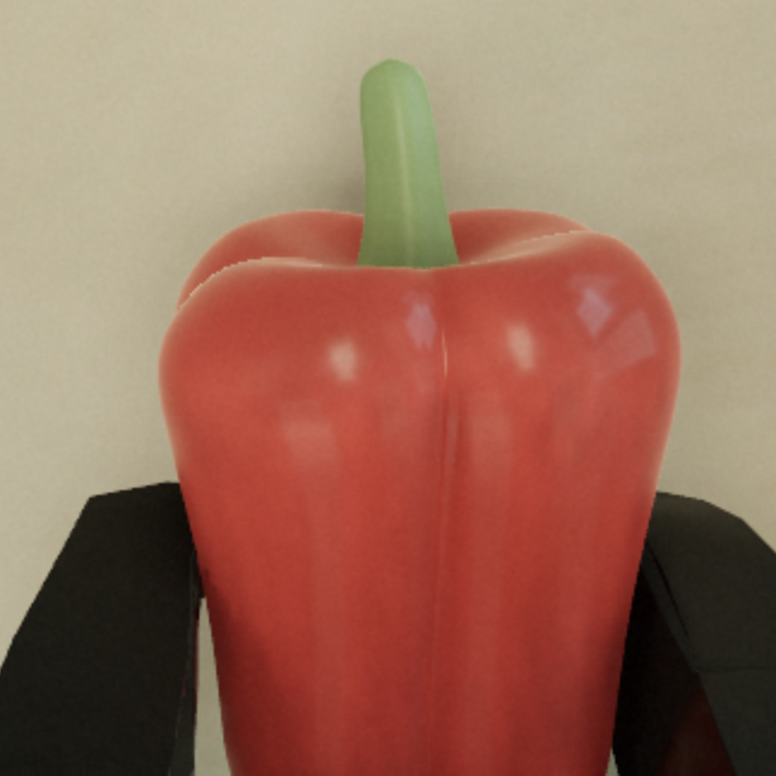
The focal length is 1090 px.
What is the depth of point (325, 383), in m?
0.079
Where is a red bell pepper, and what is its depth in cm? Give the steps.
Position in the image: (375, 527)
Edges: (163, 416), (675, 416)
Span in the image = 675 − 163 = 512 px
Actual span ≈ 4.1 cm
Distance from the camera = focal length × actual span ÷ span in the image = 1090 × 4.1 ÷ 512 = 8.7 cm
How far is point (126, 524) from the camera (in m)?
0.099
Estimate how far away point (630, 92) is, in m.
0.125
